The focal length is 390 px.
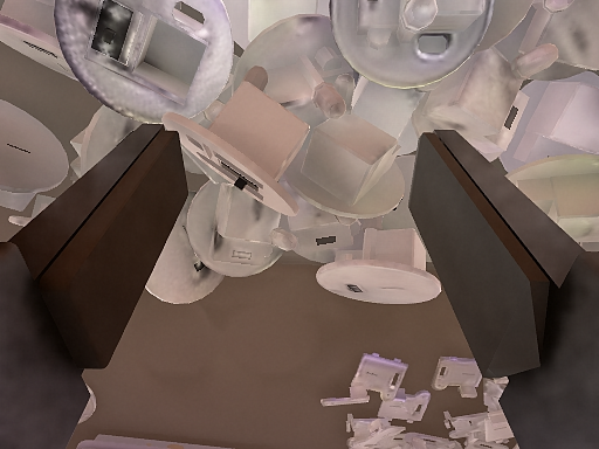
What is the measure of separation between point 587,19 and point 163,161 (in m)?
0.096

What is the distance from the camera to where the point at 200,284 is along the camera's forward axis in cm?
11.8

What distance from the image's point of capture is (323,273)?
103 mm

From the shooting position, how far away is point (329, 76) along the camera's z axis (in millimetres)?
88

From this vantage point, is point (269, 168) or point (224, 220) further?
point (224, 220)

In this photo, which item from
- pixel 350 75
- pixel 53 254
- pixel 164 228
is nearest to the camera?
pixel 53 254

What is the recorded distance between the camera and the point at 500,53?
102mm

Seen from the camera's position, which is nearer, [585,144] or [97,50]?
[97,50]

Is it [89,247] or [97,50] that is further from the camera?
[97,50]

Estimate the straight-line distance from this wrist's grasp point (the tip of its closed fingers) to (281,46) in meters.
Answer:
0.029

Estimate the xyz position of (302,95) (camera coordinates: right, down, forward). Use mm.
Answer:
(1, -28, 84)

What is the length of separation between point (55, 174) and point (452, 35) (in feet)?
0.341

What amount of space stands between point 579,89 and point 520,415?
8.6 centimetres

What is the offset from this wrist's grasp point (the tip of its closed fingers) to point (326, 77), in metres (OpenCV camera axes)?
(0.006, -0.022, 0.011)

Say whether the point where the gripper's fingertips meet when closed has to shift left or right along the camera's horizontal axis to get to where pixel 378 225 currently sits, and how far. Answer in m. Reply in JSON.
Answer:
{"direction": "right", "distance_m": 0.022}

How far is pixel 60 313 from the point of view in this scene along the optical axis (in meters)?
0.040

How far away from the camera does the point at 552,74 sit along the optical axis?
10.3 cm

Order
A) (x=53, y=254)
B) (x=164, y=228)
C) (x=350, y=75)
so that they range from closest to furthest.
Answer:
(x=53, y=254) < (x=164, y=228) < (x=350, y=75)

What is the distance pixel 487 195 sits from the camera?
53mm

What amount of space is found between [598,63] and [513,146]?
2.8 cm

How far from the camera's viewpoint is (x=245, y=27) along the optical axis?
9.9cm

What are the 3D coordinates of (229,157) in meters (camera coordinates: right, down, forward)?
(-0.012, -0.012, 0.067)

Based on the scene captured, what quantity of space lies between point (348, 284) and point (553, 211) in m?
0.058

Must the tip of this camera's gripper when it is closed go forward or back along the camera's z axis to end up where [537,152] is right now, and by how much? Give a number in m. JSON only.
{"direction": "forward", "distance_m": 0.029}

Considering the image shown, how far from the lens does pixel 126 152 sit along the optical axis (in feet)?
0.204

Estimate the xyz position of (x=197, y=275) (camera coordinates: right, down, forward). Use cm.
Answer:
(-3.1, 1.5, 11.7)

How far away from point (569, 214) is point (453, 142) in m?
0.053
